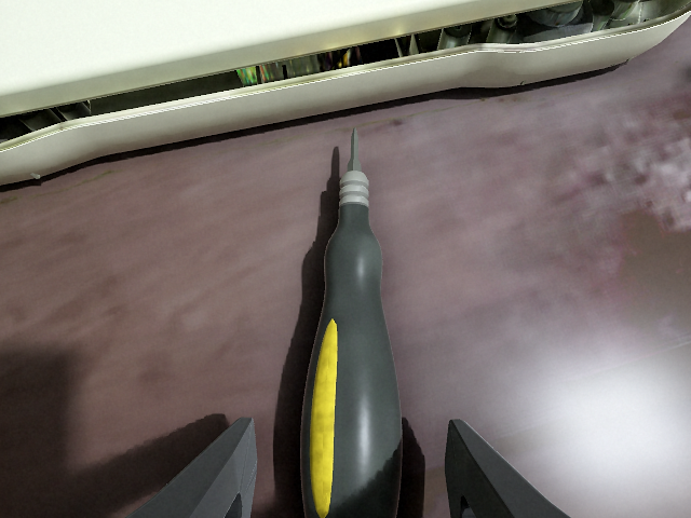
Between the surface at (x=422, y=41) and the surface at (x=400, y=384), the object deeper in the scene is the surface at (x=422, y=41).
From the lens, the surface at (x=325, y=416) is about 9.9 cm away.
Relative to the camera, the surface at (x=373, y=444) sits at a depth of 9.8 cm.
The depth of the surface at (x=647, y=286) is 12.9 cm.
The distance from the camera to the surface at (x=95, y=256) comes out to 13.4 cm.
